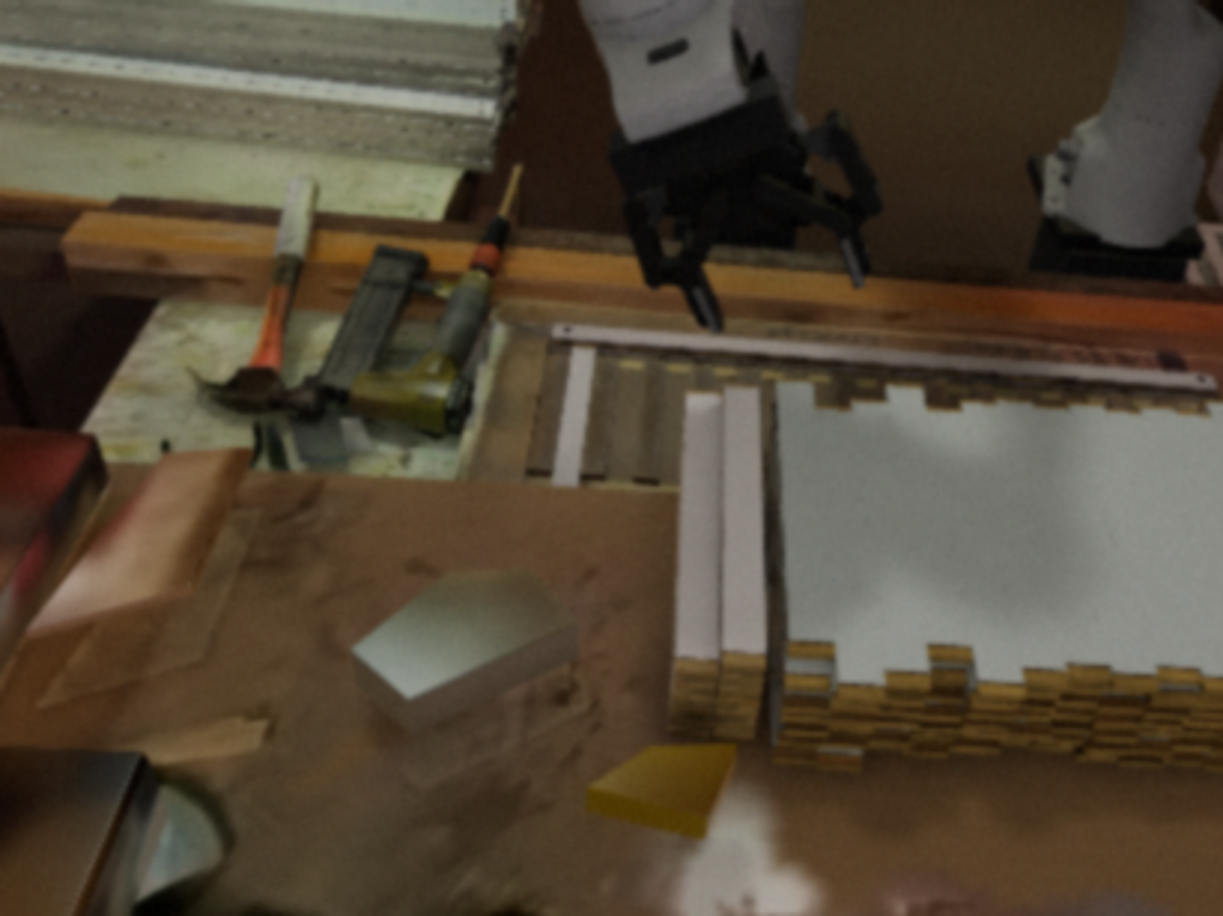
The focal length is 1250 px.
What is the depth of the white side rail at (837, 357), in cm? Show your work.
True size ≈ 66.5 cm
Endpoints: (552, 335), (1216, 387)
Size in pixels = √((1216 − 552)² + (387 − 335)²) = 666 px
Distance = focal length × true size ÷ size in pixels = 1250 × 66.5 ÷ 666 = 124.8 cm
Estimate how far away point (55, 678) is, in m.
0.67
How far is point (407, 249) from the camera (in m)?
1.23
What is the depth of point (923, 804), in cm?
66.0
